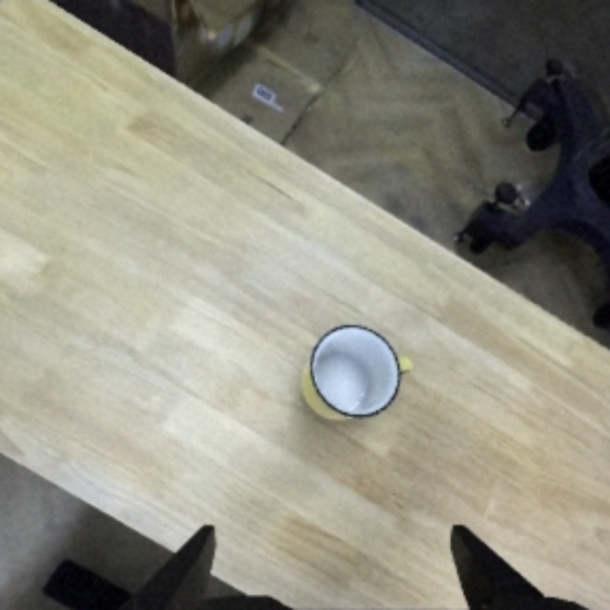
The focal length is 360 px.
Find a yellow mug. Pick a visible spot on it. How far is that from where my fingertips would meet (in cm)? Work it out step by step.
Where the fingertips would meet: pixel (333, 536), depth ≈ 13.4 cm
Yellow mug: pixel (339, 375), depth ≈ 44.1 cm
Ahead = object depth − fingertip depth = 44.1 − 13.4 = 30.7 cm
Right of the fingertips ≈ 2.1 cm
Down from the fingertips ≈ -3.2 cm
Distance = √(ahead² + right² + down²) = √(30.7² + 2.1² + (-3.2)²) = 30.9 cm
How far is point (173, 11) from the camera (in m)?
1.117
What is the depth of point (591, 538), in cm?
46.1
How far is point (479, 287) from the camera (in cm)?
54.2
